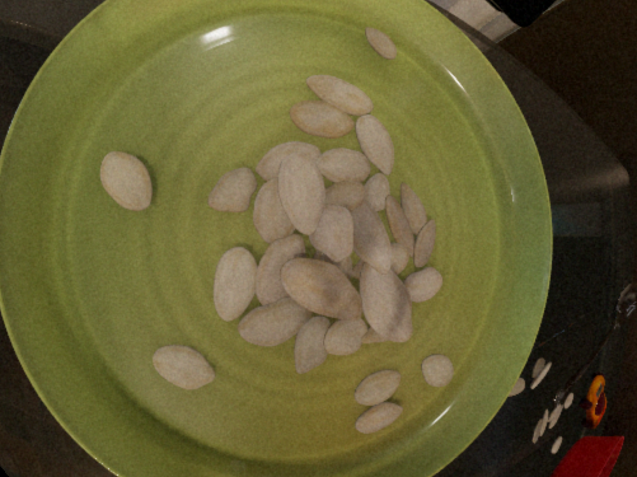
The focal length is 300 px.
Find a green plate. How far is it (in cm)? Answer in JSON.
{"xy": [87, 270], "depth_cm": 5.6}
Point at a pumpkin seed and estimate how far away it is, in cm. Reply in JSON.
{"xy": [242, 187], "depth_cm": 7.4}
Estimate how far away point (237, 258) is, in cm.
7.1
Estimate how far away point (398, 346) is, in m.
0.089
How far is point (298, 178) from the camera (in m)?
0.079
